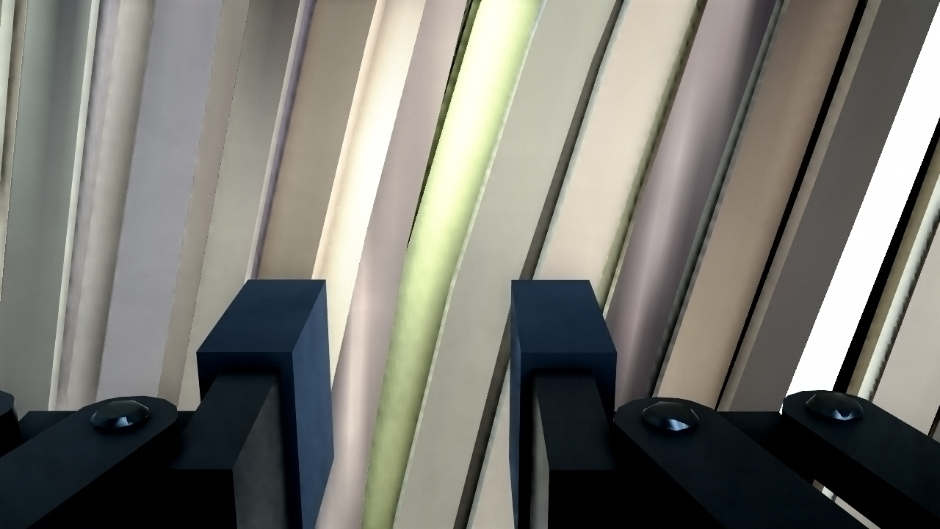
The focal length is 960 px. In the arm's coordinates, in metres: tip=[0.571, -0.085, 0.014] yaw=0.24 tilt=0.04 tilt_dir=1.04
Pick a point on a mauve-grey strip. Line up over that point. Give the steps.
Mauve-grey strip: at (731, 31)
Going straight down, the gripper lands at: (429, 243)
Error right in the picture ≈ 0.039 m
Error up in the picture ≈ 0.030 m
Picture right, in the arm's axes = (cos(yaw), sin(yaw)) = (cos(0.24), sin(0.24)) = (0.971, 0.238)
Picture up, in the arm's axes = (-sin(yaw), cos(yaw)) = (-0.238, 0.971)
Move = error right × picture right + error up × picture up = 0.039 × (0.971, 0.238) + 0.030 × (-0.238, 0.971) = (0.031, 0.038) m
Target = tip + move = (0.571, -0.085) + (0.031, 0.038) = (0.602, -0.047) m
Length of the move = √(0.031² + 0.038²) = 0.049 m
Lined up before moving (within 0.02 m)? 0.049 ≥ 0.02, so no
